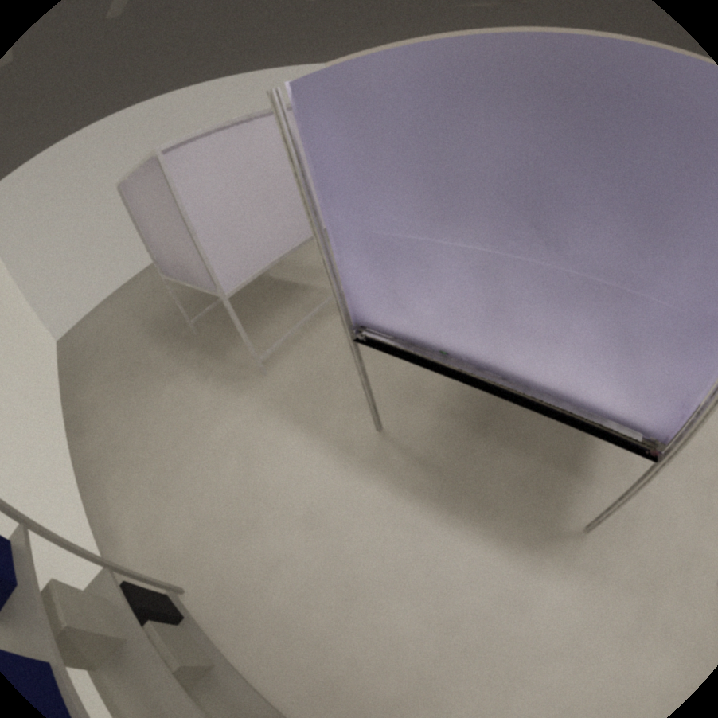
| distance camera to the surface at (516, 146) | 50cm |
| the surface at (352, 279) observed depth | 114cm |
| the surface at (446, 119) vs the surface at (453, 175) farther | The surface at (453, 175) |
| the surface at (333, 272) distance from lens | 113cm |
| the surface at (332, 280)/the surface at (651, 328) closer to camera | The surface at (651, 328) |
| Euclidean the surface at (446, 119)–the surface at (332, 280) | 69cm |
